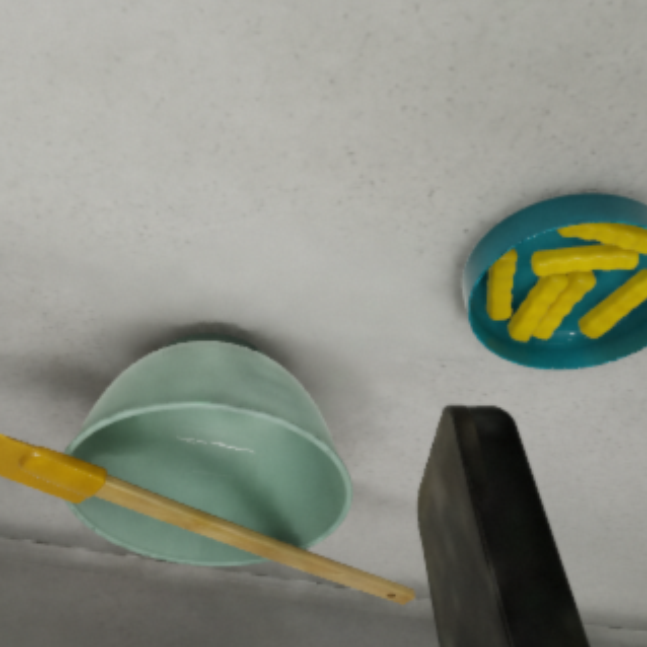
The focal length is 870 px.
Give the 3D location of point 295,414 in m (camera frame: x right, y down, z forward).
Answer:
(-0.016, 0.047, 0.471)

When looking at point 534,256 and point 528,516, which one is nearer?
point 528,516

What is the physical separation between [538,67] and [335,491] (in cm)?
26.4

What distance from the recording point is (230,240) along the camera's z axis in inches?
18.86

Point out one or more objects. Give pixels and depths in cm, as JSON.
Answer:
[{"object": "orange spatula", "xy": [57, 469], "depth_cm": 46.9}]

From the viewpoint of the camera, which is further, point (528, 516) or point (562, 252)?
point (562, 252)

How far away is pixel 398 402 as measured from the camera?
0.591m

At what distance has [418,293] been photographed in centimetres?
51.5

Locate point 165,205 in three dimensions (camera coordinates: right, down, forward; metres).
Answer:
(-0.084, -0.063, 0.459)

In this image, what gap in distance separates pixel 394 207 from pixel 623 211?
111mm

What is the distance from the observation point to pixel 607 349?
0.528 metres

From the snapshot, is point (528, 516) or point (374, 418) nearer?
point (528, 516)

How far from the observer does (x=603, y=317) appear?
51.3cm

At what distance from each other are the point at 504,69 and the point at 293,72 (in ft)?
0.317

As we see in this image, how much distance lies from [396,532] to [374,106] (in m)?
0.397

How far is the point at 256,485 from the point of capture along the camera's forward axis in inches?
22.89

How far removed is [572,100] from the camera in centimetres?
42.0

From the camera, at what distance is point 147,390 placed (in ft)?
1.513
